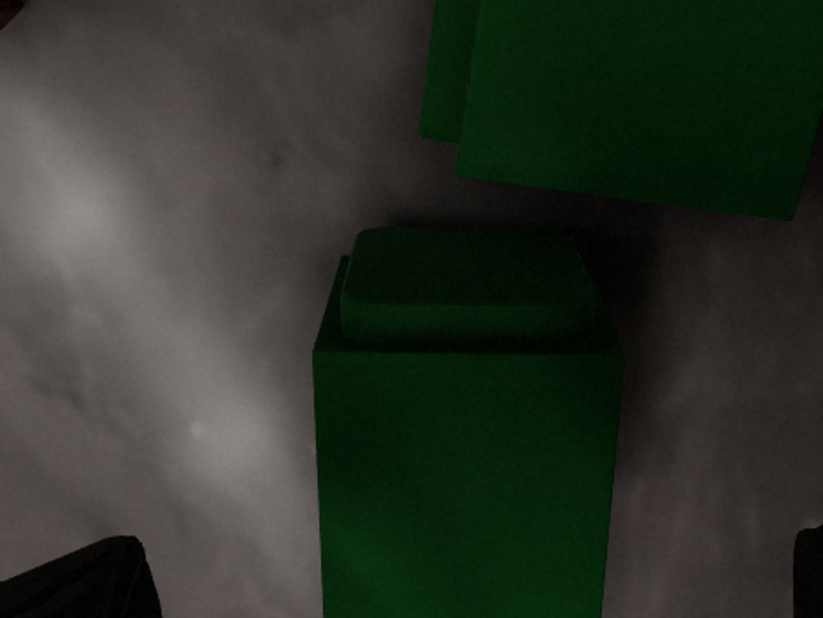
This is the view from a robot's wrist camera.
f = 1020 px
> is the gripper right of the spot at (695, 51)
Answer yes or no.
no
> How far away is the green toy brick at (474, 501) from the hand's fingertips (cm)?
Approximately 1.3 centimeters.
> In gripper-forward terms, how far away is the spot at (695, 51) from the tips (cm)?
Approx. 2.9 centimeters.
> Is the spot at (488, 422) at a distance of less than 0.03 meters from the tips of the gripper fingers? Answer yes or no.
yes
